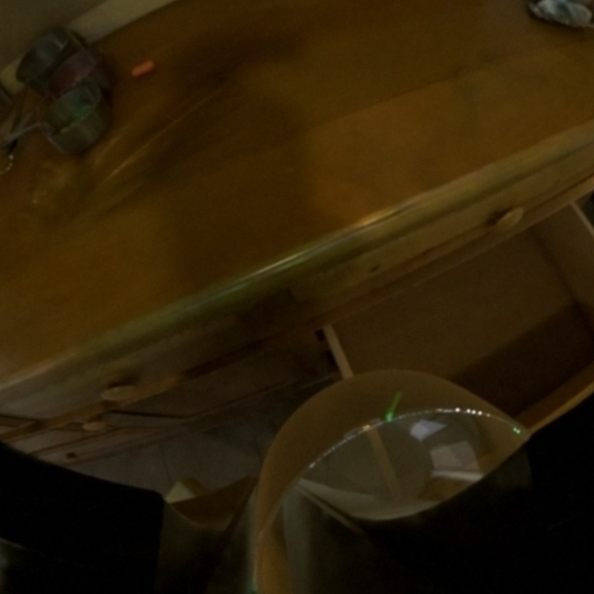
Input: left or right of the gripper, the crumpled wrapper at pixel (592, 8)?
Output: right
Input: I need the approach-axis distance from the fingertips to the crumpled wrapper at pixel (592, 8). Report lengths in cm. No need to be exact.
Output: 18
